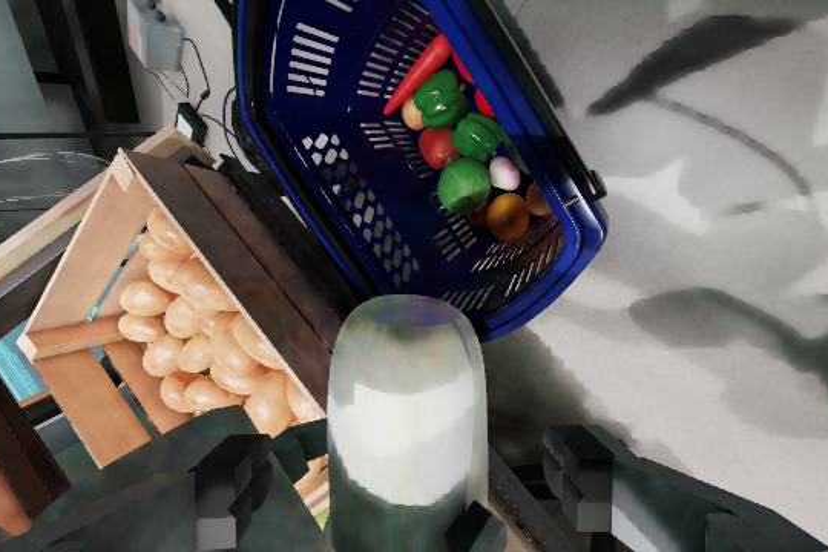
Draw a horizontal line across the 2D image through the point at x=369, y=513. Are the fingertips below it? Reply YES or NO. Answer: NO.
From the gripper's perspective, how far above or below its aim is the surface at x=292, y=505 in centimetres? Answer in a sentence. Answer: Shift 3.6 cm down to line up.
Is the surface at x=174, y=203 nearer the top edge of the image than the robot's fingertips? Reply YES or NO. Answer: YES.
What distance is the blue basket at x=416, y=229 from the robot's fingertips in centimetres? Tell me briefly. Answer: approx 45.0 cm
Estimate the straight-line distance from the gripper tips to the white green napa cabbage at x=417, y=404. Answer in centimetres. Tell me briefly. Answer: Estimated at 1.3 cm.
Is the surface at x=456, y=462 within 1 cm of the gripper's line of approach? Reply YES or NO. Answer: NO
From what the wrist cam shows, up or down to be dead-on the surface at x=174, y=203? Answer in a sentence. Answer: The gripper should go up.
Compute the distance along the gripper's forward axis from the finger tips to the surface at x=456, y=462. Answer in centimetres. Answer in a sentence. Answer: The surface at x=456, y=462 is 1.8 cm ahead.
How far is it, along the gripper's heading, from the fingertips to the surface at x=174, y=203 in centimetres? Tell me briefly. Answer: Around 26.3 cm to go.
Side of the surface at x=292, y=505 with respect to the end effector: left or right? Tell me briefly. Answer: Hmm, left.
